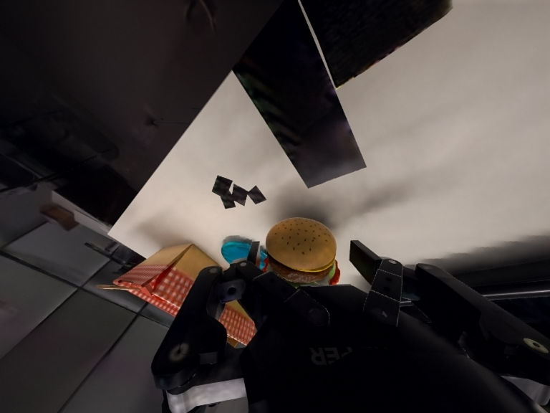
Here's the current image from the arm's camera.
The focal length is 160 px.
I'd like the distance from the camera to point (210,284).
About 8.8 centimeters.
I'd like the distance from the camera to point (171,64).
About 83.0 centimeters.
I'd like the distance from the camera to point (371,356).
About 3.4 centimeters.
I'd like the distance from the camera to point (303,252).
About 13.1 centimeters.
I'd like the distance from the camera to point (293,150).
About 13.4 centimeters.
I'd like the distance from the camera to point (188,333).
About 6.1 centimeters.
